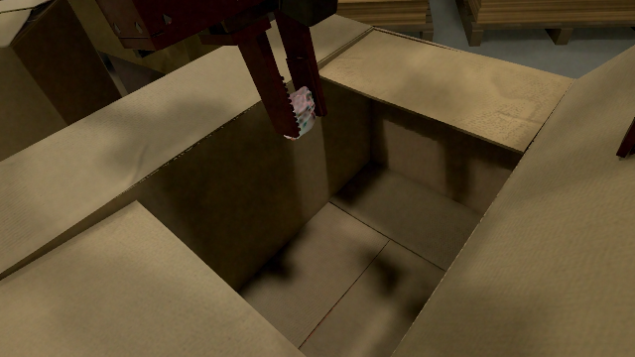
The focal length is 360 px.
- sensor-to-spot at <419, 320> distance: 20.8 cm
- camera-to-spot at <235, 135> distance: 37.9 cm
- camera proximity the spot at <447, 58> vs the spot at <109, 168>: The spot at <109, 168>
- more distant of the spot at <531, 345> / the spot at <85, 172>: The spot at <85, 172>
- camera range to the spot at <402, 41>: 46.2 cm
